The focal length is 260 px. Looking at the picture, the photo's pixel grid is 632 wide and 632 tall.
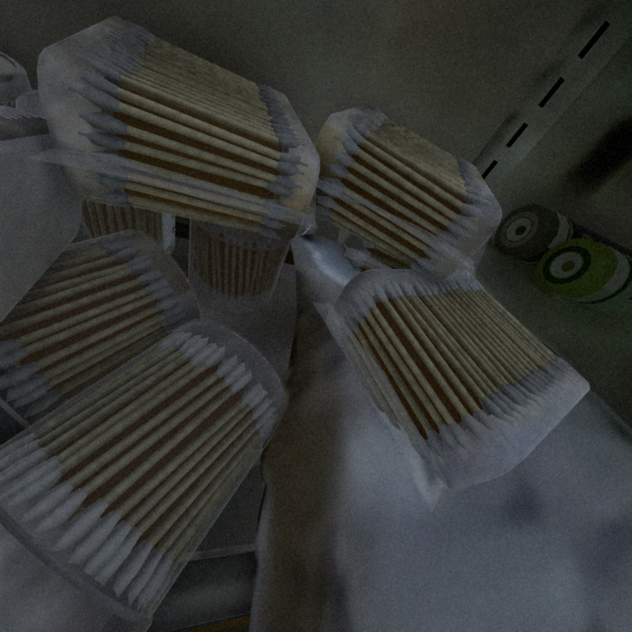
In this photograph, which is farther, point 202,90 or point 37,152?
point 202,90

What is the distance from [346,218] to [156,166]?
0.07m

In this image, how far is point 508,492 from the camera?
80mm

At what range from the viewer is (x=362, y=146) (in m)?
0.10

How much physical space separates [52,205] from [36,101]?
0.08 metres

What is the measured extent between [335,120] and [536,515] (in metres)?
0.15

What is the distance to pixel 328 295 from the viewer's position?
134mm

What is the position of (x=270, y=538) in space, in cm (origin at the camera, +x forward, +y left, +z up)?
(9.0, 1.6, -7.9)

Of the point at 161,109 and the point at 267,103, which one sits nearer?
the point at 161,109

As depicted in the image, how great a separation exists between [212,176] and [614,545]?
0.18 m

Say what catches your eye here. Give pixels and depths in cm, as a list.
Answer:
- tilted swab pack (242, 162): 8.7 cm
- swab tub (243, 286): 14.9 cm
- green cylinder (568, 266): 19.8 cm

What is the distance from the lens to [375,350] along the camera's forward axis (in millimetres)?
100

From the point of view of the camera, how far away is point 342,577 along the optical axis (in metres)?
0.05

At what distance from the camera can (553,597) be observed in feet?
0.21

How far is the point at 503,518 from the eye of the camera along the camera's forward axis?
0.241 ft

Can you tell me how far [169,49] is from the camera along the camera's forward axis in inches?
4.22

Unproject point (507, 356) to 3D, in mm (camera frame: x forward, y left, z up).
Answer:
(99, -74, -16)

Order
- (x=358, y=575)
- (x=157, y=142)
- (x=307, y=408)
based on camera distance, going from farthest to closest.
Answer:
1. (x=307, y=408)
2. (x=157, y=142)
3. (x=358, y=575)
